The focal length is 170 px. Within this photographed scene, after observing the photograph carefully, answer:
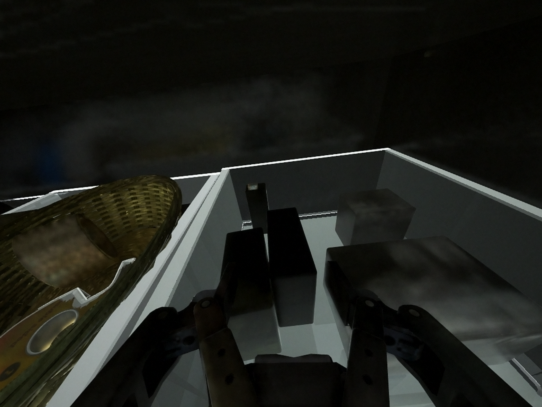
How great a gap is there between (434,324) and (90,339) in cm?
17.1

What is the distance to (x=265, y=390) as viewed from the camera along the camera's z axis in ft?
0.182

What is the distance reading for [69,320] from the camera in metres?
0.133

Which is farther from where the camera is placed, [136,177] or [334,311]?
[136,177]

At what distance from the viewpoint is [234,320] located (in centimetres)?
12.3

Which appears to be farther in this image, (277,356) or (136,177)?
(136,177)

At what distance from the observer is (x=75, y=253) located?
14.4 centimetres

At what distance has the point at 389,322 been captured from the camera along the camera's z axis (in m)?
0.082

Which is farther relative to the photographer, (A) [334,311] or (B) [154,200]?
(B) [154,200]

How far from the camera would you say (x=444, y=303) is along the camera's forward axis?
0.128 meters

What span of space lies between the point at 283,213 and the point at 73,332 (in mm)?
178

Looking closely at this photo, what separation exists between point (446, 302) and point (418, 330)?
0.090 m

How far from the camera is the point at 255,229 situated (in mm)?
192

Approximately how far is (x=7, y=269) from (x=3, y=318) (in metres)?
0.041

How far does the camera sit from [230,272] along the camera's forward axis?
116mm

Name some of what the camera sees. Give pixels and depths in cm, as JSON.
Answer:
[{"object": "brown tape roll", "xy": [55, 253], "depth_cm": 13.8}, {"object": "black box", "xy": [292, 275], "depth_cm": 13.9}]

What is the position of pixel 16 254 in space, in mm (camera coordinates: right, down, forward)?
(-194, 39, 129)

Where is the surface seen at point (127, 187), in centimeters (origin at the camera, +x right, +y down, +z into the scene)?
(-19.0, -2.1, 22.4)
